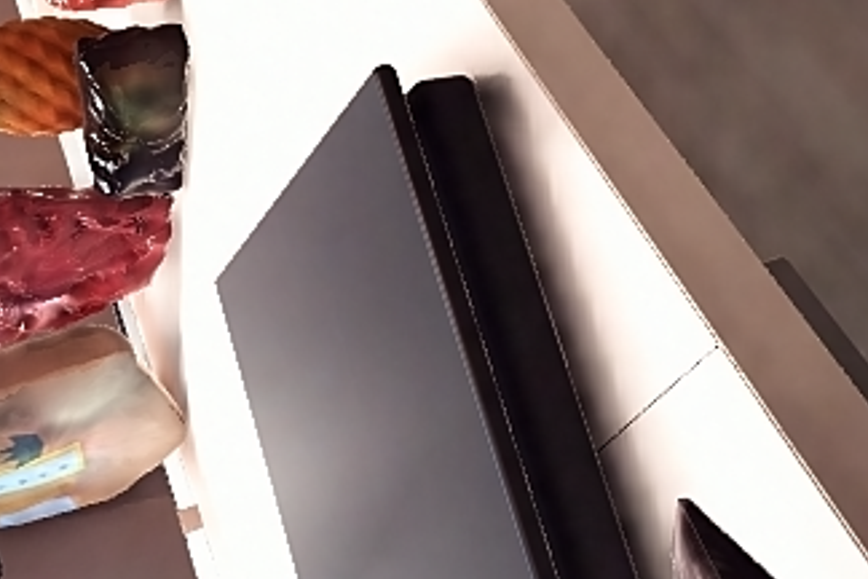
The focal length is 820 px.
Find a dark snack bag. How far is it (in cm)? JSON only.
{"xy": [132, 121], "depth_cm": 45.5}
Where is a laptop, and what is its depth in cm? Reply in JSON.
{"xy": [446, 432], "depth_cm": 19.4}
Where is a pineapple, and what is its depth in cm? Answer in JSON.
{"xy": [20, 62], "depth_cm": 49.8}
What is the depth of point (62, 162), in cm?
97.4
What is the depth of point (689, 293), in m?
0.164
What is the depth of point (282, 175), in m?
0.362
